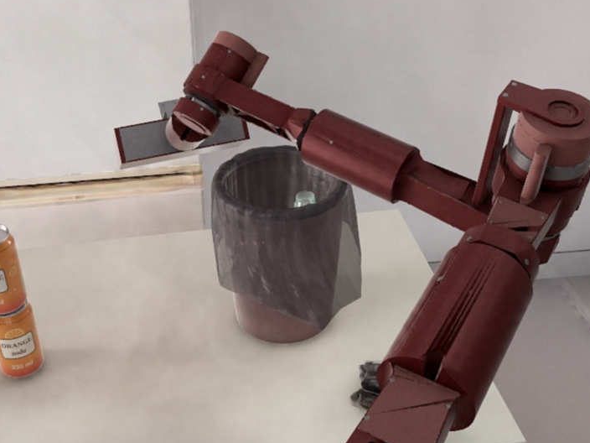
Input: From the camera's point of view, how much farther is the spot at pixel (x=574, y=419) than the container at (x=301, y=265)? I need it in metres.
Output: 1.04 m.
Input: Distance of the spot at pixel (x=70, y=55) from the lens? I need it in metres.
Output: 1.50 m.
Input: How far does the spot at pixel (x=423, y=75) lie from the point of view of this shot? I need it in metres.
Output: 2.30 m.
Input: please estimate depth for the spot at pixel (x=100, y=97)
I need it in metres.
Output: 1.55 m.
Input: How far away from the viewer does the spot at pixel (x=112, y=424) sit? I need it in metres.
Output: 1.20 m.
